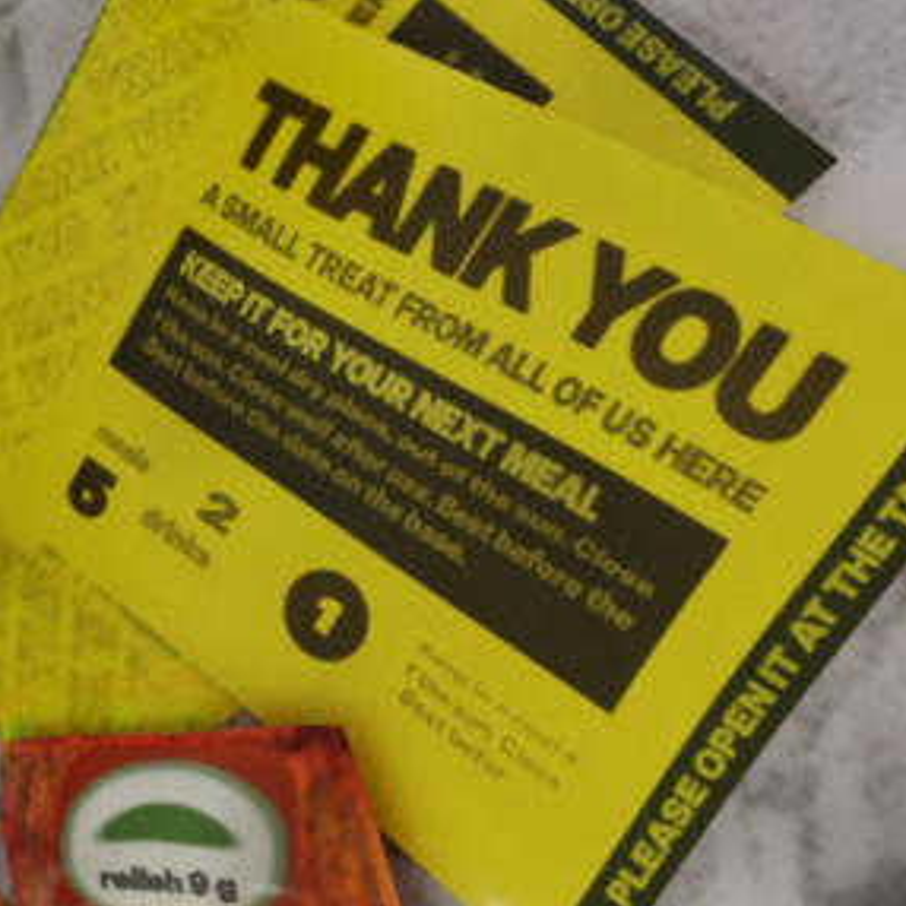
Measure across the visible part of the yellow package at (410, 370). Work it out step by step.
Actual size: about 15.1 cm
Endpoints: (53, 104), (819, 674)
Size in the image = sqrt((819 - 53)^2 + (674 - 104)^2) = 955 px
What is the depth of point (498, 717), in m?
0.119
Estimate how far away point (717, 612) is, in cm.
11.0
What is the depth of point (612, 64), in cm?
12.1
